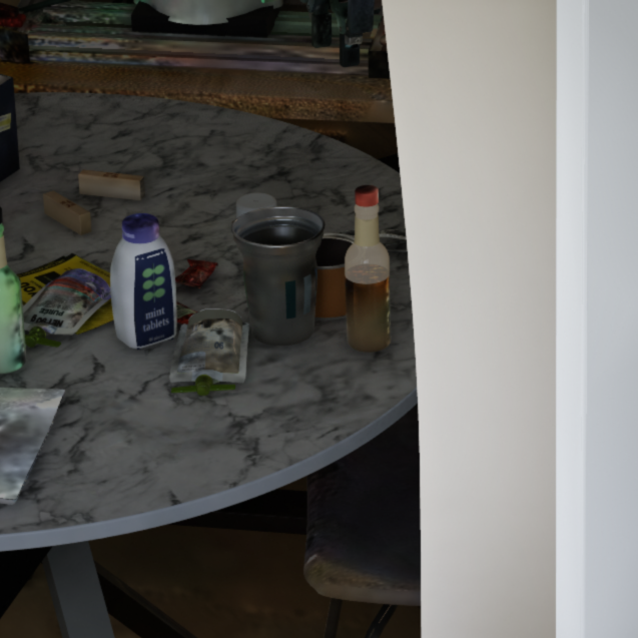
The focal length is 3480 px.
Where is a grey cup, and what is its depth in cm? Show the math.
Location: (285, 320)
Edges: (274, 206), (301, 342)
Apparent size = sqrt((301 - 274)**2 + (342 - 206)**2) = 139 px
Actual size ~ 14.4 cm
Distance = focal length * actual size / apparent size = 3480 * 14.4 / 139 = 360.5 cm
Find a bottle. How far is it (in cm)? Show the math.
Location: (368, 280)
Edges: (344, 278), (389, 277)
Apparent size = sqrt((389 - 344)**2 + (278 - 277)**2) = 45 px
Actual size ~ 4.6 cm
Distance = focal length * actual size / apparent size = 3480 * 4.6 / 45 = 355.7 cm
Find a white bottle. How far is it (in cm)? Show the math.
Location: (143, 301)
Edges: (111, 294), (176, 291)
Apparent size = sqrt((176 - 111)**2 + (294 - 291)**2) = 65 px
Actual size ~ 6.7 cm
Distance = focal length * actual size / apparent size = 3480 * 6.7 / 65 = 358.7 cm
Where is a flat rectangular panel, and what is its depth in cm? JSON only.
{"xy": [9, 441], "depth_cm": 341.7}
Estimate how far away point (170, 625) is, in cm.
408.5
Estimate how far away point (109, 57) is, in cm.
433.7
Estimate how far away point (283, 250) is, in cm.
352.8
